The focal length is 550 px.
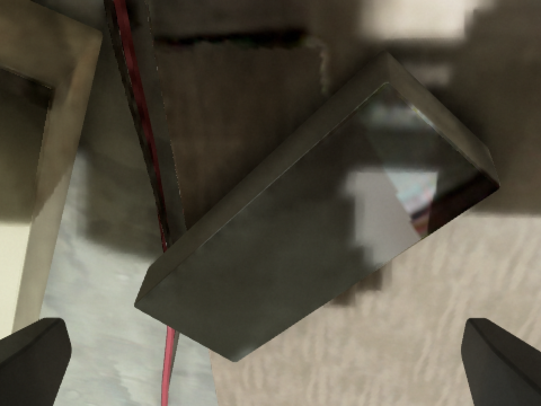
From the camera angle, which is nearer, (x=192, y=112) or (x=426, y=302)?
(x=192, y=112)

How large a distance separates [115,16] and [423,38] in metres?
0.085

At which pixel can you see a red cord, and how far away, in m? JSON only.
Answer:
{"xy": [139, 97], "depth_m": 0.172}

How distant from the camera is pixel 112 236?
21.5 cm

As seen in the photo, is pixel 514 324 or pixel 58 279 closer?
pixel 514 324

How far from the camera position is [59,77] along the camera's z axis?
0.138 metres

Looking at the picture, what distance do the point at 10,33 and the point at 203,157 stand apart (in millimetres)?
58

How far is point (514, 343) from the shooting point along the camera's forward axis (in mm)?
100

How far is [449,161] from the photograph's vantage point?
130 mm

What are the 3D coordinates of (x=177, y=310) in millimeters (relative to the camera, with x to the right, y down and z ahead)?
(-30, 34, 178)

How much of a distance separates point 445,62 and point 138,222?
126 mm

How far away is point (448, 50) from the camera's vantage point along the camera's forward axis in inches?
5.18

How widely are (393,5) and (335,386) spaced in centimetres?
15.8

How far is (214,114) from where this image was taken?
15.1cm

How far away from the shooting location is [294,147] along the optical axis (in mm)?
142

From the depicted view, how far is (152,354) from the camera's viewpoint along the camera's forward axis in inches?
10.33

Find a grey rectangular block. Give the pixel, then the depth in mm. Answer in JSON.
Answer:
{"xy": [317, 226], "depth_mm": 148}

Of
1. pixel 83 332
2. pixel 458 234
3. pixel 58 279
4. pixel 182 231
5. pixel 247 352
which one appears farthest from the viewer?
pixel 83 332

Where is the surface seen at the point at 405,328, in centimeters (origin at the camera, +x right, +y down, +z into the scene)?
(4.9, 4.6, 19.9)
